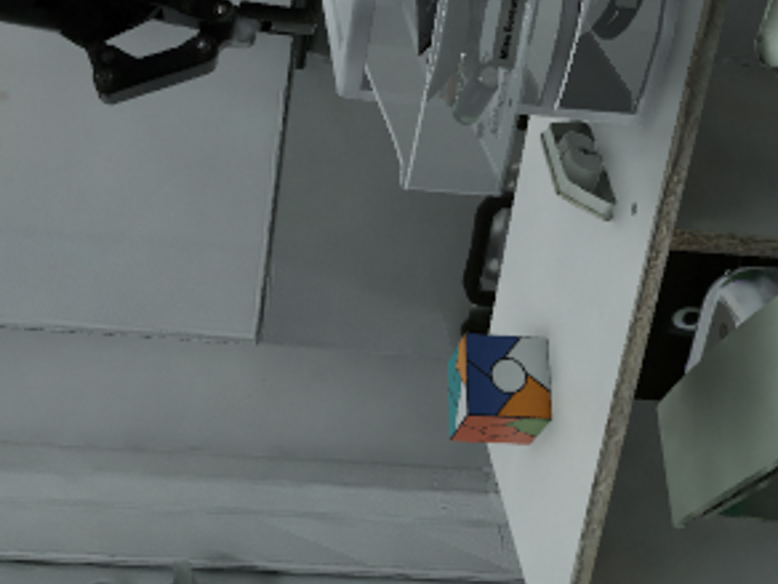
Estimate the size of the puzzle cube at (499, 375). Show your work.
True size ≈ 7.4 cm
Edges: (499, 336), (499, 442)
Size in pixels = 442 − 336 = 106 px
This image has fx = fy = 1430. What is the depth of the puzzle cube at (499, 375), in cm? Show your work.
Distance from the camera = focal length × true size ÷ size in pixels = 1430 × 7.4 ÷ 106 = 99.8 cm
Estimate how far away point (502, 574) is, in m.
1.918
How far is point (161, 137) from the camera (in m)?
1.956
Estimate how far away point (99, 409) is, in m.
1.936
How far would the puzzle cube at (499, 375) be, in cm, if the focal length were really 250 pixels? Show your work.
Distance from the camera = focal length × true size ÷ size in pixels = 250 × 7.4 ÷ 106 = 17.5 cm
